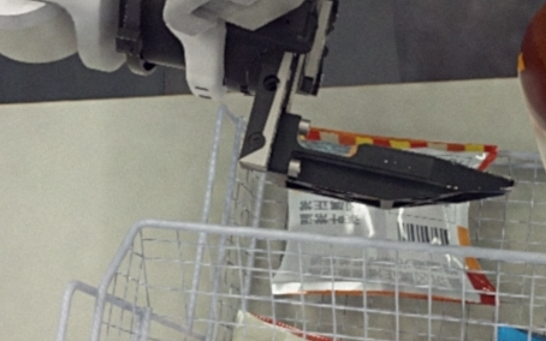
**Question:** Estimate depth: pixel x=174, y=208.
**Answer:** The camera is 700mm from pixel x=174, y=208.

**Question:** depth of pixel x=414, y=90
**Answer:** Depth: 684mm.

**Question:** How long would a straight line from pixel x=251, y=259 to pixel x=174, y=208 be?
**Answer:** Best guess: 59mm.

